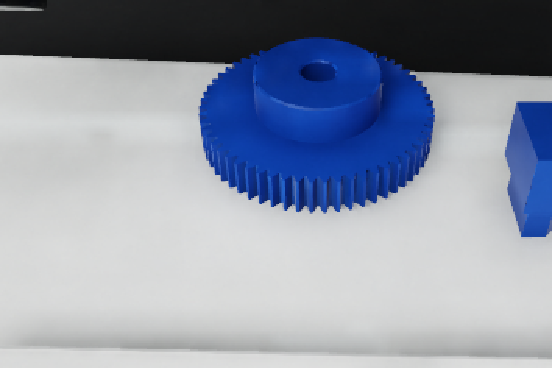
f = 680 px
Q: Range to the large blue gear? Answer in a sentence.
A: Relative to the camera, the large blue gear sits at a depth of 167 mm.
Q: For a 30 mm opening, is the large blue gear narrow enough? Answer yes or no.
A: No
